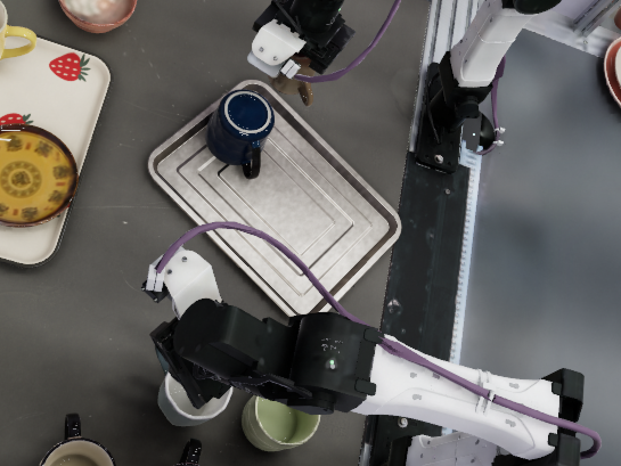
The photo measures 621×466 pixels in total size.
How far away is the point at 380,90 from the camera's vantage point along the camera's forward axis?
4.777 ft

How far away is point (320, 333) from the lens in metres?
0.759

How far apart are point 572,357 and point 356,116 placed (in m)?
0.515

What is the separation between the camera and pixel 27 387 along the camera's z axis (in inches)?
43.21

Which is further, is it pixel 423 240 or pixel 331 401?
pixel 423 240

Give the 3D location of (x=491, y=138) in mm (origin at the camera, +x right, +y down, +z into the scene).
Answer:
(316, -165, 1526)

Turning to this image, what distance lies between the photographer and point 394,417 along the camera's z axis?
4.025 ft

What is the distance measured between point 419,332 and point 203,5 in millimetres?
626

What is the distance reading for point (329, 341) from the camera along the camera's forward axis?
2.476 feet

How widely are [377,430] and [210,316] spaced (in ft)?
1.729

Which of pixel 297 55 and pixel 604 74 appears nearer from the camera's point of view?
pixel 297 55

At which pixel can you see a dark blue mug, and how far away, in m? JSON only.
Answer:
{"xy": [243, 122], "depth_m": 1.246}

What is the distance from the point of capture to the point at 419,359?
0.759 m

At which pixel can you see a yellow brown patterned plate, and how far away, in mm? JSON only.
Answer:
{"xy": [29, 178], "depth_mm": 1190}

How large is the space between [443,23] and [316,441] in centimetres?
78.6

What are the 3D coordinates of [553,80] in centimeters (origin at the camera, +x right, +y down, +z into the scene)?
(44.0, -27.7, 158.9)

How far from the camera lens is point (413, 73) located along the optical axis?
58.77 inches

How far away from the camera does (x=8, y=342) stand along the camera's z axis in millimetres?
1110

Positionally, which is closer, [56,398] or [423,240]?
[56,398]
